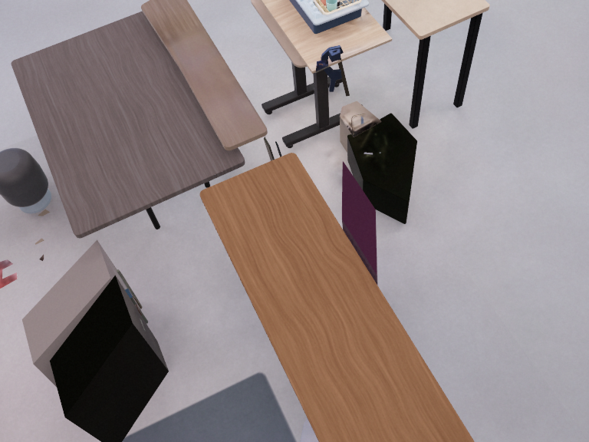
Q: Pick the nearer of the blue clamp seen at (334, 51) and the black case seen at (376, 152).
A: the blue clamp
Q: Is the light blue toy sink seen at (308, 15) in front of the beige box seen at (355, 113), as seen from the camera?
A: yes
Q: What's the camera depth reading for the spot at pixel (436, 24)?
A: Looks like 279 centimetres.
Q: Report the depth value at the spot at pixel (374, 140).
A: The spot at pixel (374, 140) sits about 307 centimetres away.
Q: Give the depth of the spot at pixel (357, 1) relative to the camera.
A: I'd say 276 centimetres.
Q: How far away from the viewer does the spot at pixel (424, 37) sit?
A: I'd say 278 centimetres.
